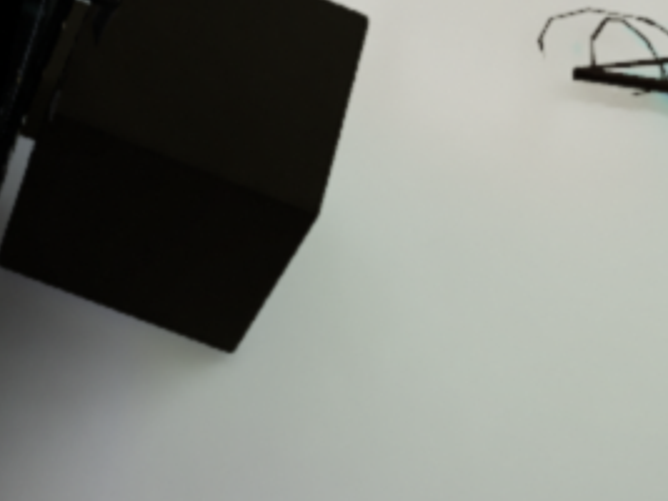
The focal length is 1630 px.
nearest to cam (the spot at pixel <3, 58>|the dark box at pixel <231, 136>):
the spot at pixel <3, 58>
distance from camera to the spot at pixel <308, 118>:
2.1 metres
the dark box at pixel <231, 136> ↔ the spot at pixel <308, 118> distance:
0.1 metres
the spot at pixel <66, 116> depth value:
1.9 metres
